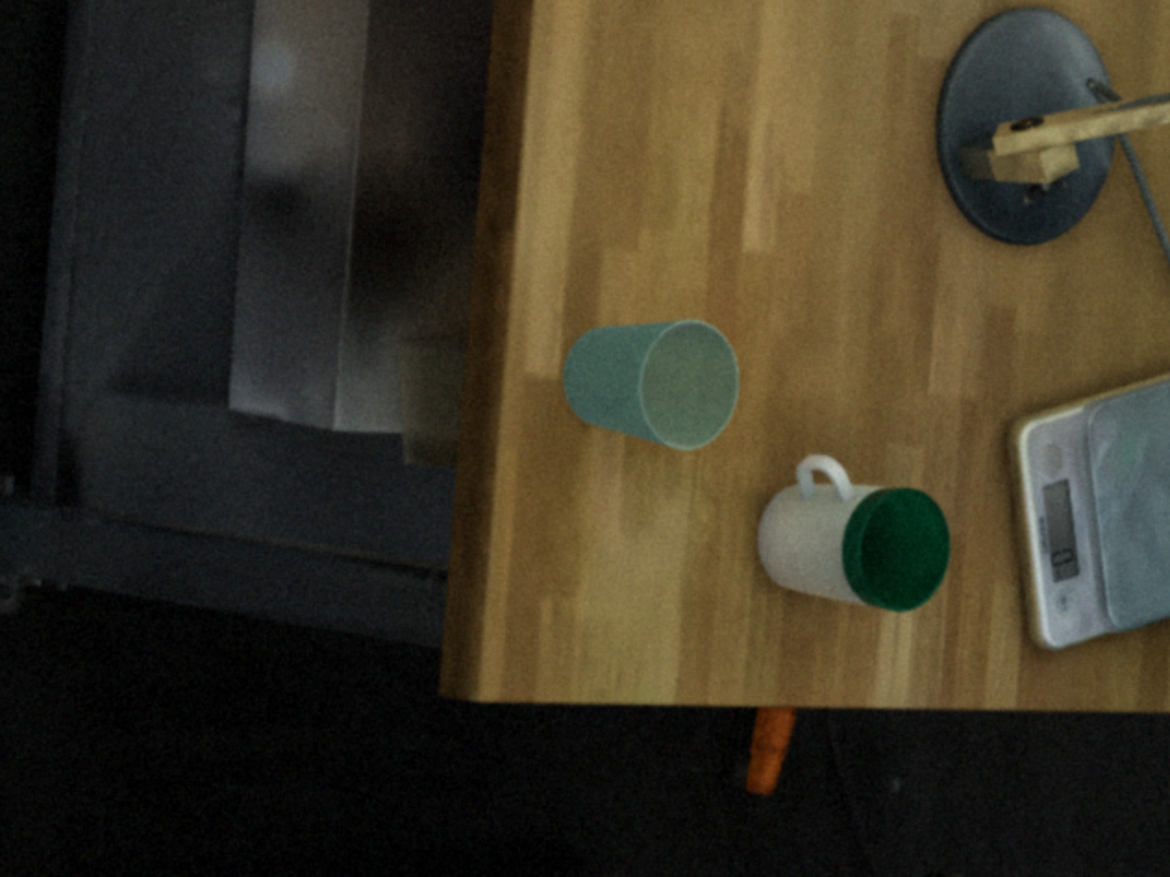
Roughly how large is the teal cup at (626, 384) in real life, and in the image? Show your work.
Physical size ≈ 10.3 cm
Edge pixels: (565, 384), (738, 384)
Size in pixels = 738 − 565 = 173 px
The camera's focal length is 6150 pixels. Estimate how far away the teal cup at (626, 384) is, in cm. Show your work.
Distance from the camera = focal length × physical size / size in pixels = 6150 × 10.3 / 173 = 366.2 cm
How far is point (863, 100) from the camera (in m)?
3.79
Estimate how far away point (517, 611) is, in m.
3.62
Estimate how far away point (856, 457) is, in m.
3.79
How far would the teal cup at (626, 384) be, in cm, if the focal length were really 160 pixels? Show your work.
Distance from the camera = focal length × physical size / size in pixels = 160 × 10.3 / 173 = 9.5 cm
